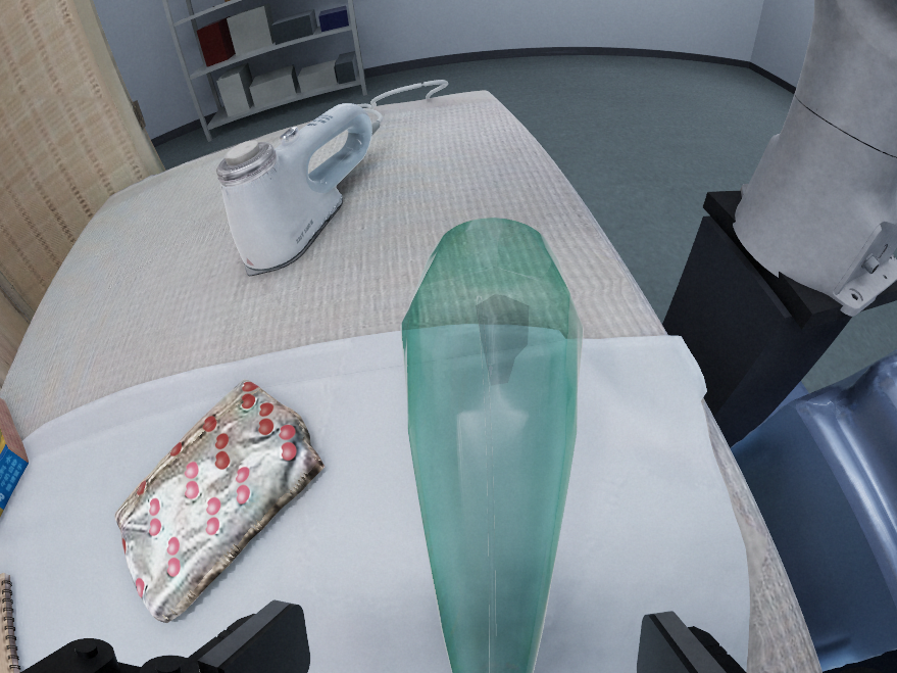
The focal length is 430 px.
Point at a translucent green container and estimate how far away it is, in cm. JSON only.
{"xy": [507, 297], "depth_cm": 18.8}
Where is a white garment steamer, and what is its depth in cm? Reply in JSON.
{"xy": [296, 206], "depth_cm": 33.9}
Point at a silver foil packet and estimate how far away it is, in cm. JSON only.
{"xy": [164, 553], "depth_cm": 17.9}
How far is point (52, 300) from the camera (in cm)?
34.5
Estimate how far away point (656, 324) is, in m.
0.306
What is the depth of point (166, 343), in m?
0.298
